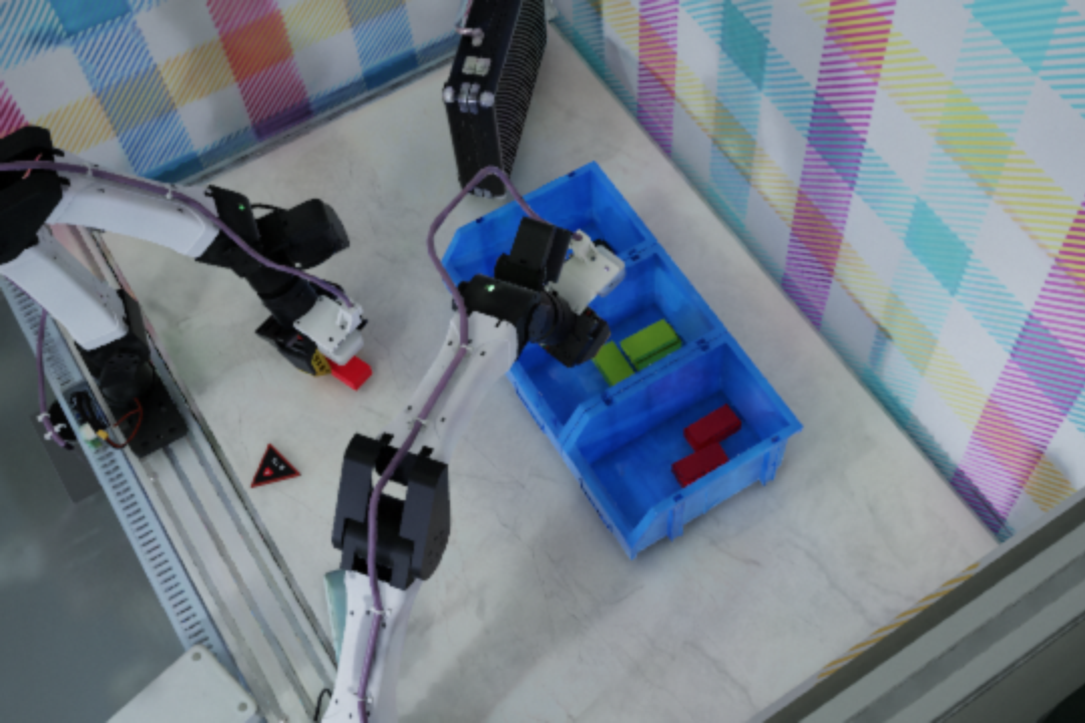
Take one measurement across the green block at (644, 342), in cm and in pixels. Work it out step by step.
Real size ≈ 6.7 cm
Opposite edges: (625, 352), (671, 329)
Size in the image = √((671 - 625)² + (352 - 329)²) = 51 px
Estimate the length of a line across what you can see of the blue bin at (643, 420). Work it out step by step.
Real size ≈ 24.9 cm
Opposite edges: (589, 500), (773, 388)
Size in the image = √((773 - 589)² + (500 - 388)²) = 215 px
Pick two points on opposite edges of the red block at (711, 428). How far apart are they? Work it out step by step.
Real size ≈ 6.5 cm
Opposite edges: (689, 442), (735, 415)
Size in the image = √((735 - 689)² + (442 - 415)²) = 53 px
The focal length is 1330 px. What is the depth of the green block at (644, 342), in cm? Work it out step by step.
Depth = focal length · real size / size in the image = 1330 · 6.7 / 51 = 174.7 cm
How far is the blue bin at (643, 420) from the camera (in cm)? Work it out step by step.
Depth = focal length · real size / size in the image = 1330 · 24.9 / 215 = 154.0 cm
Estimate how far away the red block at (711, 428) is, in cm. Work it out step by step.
Depth = focal length · real size / size in the image = 1330 · 6.5 / 53 = 163.1 cm
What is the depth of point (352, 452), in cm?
117.1
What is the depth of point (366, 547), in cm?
120.0
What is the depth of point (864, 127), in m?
1.42
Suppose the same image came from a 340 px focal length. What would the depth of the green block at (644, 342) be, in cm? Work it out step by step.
Depth = focal length · real size / size in the image = 340 · 6.7 / 51 = 44.7 cm
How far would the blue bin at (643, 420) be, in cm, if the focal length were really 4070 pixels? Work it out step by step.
Depth = focal length · real size / size in the image = 4070 · 24.9 / 215 = 471.4 cm
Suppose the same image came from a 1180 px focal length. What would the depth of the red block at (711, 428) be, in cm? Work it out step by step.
Depth = focal length · real size / size in the image = 1180 · 6.5 / 53 = 144.7 cm
